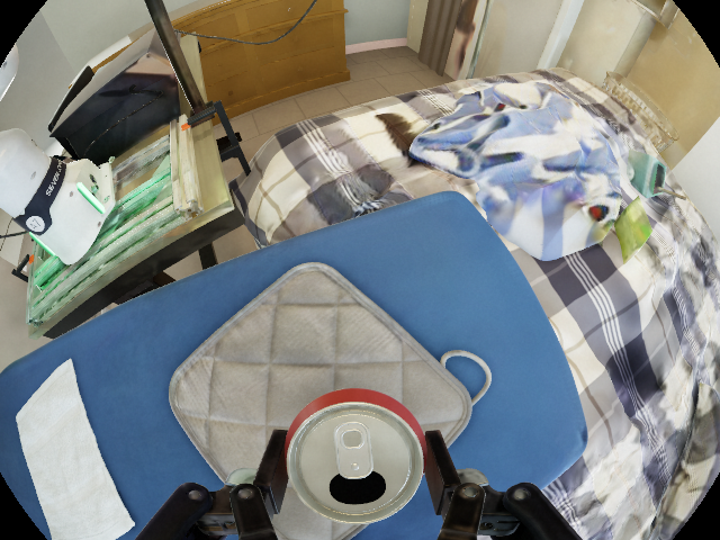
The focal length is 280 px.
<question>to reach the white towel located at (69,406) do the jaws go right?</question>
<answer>no</answer>
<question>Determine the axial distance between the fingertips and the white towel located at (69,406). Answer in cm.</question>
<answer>5 cm.</answer>
